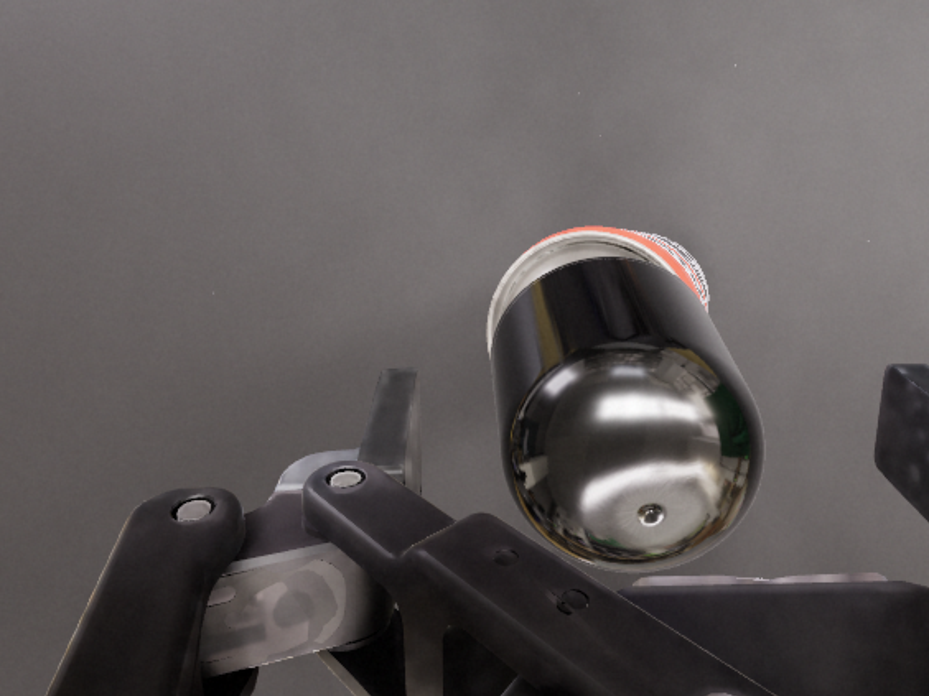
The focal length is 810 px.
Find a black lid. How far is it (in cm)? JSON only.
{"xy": [616, 372], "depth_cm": 14.6}
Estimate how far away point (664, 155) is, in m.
0.324
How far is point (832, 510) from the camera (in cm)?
30.6
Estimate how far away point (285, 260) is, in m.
0.376
